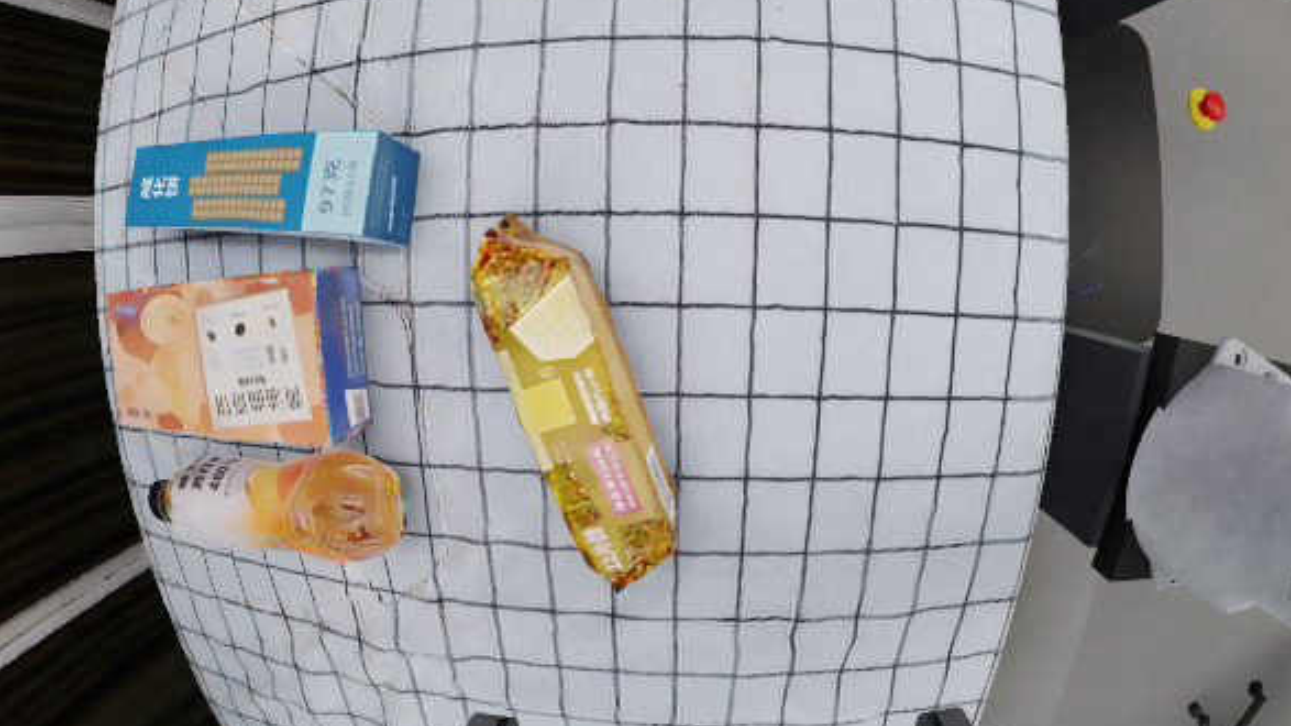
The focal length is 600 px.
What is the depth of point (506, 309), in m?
0.252
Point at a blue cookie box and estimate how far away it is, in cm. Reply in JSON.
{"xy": [258, 172], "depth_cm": 24.5}
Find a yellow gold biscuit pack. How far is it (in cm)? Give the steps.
Location: (597, 496)
Edge pixels: (508, 215), (643, 575)
Apparent size = sqrt((643 - 508)^2 + (575 - 215)^2) = 384 px
True size: about 19.0 cm
Distance from the camera = focal length * true size / apparent size = 600 * 19.0 / 384 = 29.7 cm
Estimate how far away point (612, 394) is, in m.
0.265
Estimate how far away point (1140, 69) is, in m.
0.749
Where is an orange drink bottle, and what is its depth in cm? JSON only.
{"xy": [254, 493], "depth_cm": 27.0}
